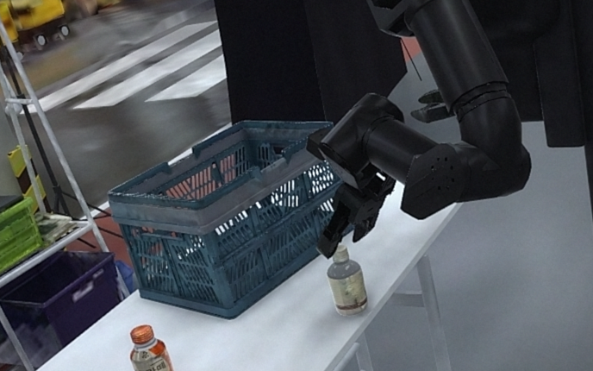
> What is the depth value of the dark teal basket @ column 271, row 255?
[1] 50 centimeters
[2] 94 centimeters
[3] 333 centimeters
[4] 177 centimeters
4
> What is the depth value of the bottle @ column 342, row 281?
[1] 96 centimeters
[2] 156 centimeters
2
> What is the depth value of point column 402, row 135?
[1] 121 centimeters
[2] 216 centimeters
[3] 385 centimeters
[4] 688 centimeters
1
